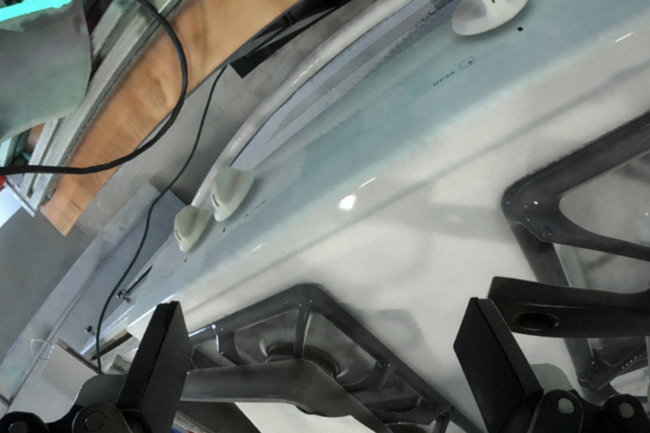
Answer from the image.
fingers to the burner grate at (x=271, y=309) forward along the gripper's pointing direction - 133 millimetres
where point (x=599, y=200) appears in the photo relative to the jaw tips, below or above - above
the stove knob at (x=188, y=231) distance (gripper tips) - 269 millimetres
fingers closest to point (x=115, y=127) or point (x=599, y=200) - point (x=599, y=200)
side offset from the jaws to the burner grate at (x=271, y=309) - left by 29 millimetres
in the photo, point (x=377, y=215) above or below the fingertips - above
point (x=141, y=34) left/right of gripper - left
